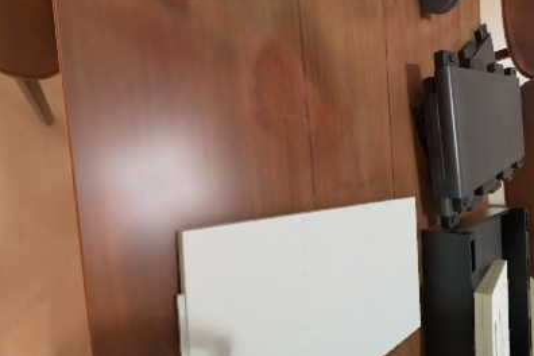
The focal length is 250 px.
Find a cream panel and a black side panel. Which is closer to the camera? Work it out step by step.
Cream panel: pixel (492, 309), depth ≈ 28.4 cm
Black side panel: pixel (492, 122), depth ≈ 39.1 cm
Comparison: 28.4 < 39.1
Answer: cream panel
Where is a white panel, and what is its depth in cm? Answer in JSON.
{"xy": [341, 269], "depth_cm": 23.3}
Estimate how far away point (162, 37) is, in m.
0.153
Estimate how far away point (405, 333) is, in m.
0.300
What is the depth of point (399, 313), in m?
0.293
